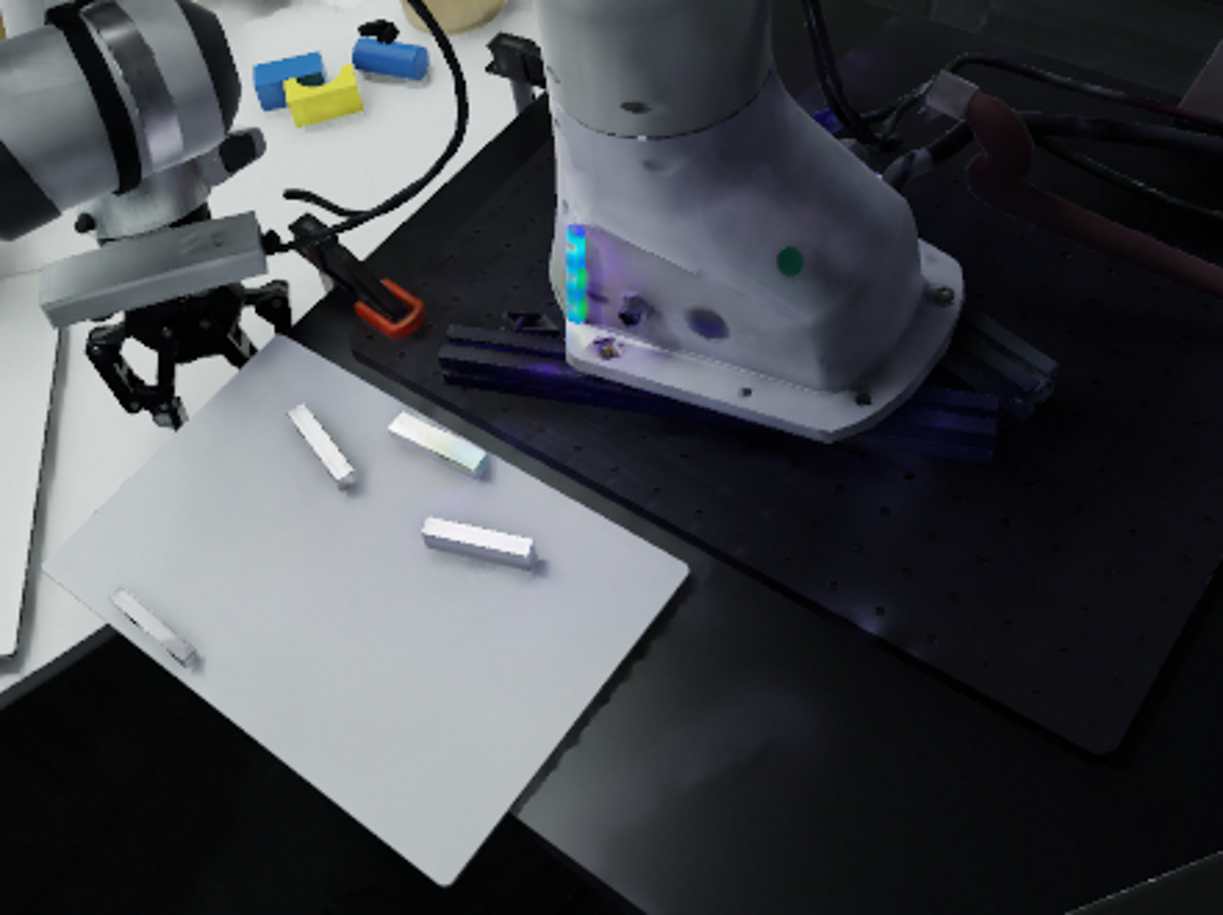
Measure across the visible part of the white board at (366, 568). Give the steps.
True size ≈ 17.5 cm
Edge pixels: (244, 729), (446, 465)
Size in the image = sqrt((446 - 244)^2 + (729 - 465)^2) = 332 px
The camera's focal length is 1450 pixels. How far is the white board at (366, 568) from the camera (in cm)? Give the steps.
Depth = focal length * true size / size in the image = 1450 * 17.5 / 332 = 76.4 cm
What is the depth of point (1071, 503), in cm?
71.2
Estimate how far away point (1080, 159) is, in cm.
82.9
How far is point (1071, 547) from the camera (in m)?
0.696
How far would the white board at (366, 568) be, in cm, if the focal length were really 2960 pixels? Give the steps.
Depth = focal length * true size / size in the image = 2960 * 17.5 / 332 = 156.0 cm
